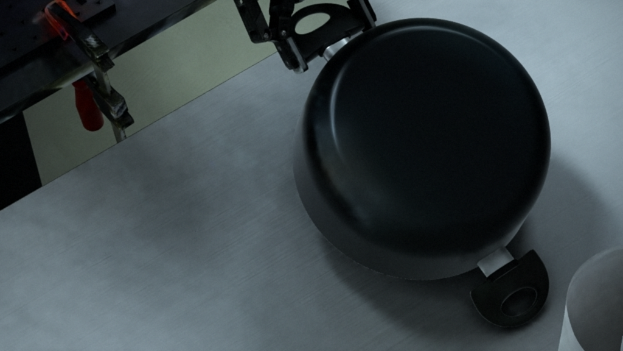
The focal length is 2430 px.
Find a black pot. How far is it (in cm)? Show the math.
Position in the image: (452, 131)
Opposite edges: (417, 279), (420, 17)
Span in pixels = sqrt((420 - 417)^2 + (279 - 17)^2) = 262 px
Actual span: about 24.9 cm
Depth = focal length * actual span / span in pixels = 2430 * 24.9 / 262 = 230.9 cm
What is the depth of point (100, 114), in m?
2.640
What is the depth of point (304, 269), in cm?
238.6
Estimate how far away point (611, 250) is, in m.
2.047
